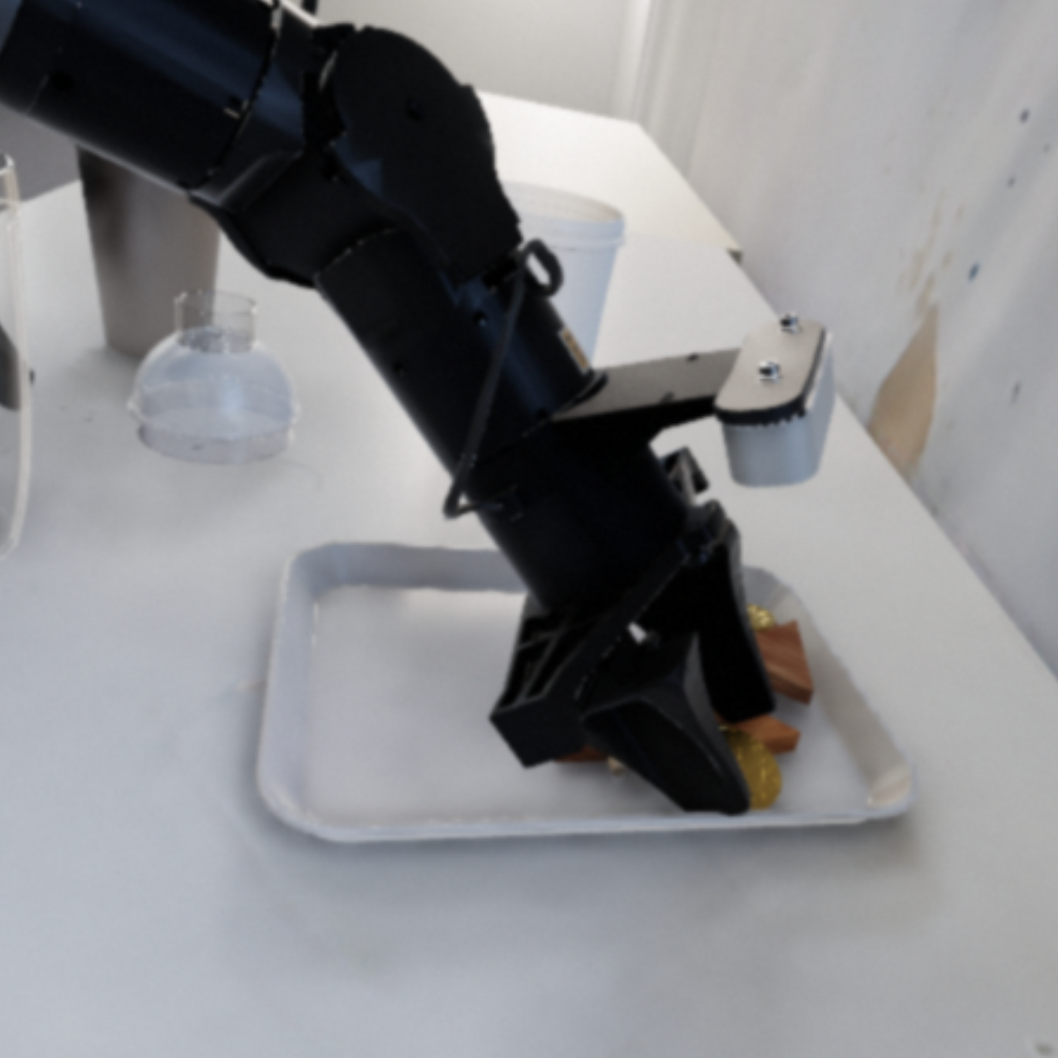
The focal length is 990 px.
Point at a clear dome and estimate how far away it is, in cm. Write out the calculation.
Position in the image: (183, 391)
Opposite edges: (214, 291), (214, 463)
Size in the image = 463 - 291 = 172 px
True size ≈ 9.5 cm
Distance = focal length · true size / size in the image = 990 · 9.5 / 172 = 54.7 cm
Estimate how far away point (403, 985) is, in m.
0.274
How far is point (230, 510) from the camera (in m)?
0.479
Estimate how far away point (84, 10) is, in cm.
21.8
